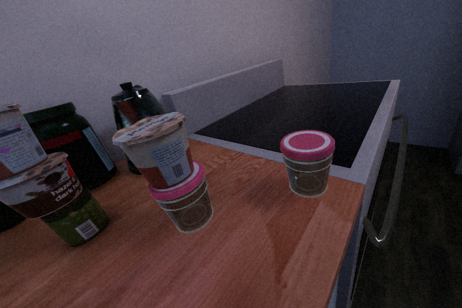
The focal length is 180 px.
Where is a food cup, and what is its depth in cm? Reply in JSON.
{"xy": [31, 195], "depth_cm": 24.1}
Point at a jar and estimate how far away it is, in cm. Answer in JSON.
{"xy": [315, 162], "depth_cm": 25.0}
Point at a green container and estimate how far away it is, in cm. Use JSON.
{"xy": [84, 228], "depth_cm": 29.4}
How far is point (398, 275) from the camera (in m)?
0.896
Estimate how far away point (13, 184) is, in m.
0.227
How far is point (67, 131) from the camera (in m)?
0.391
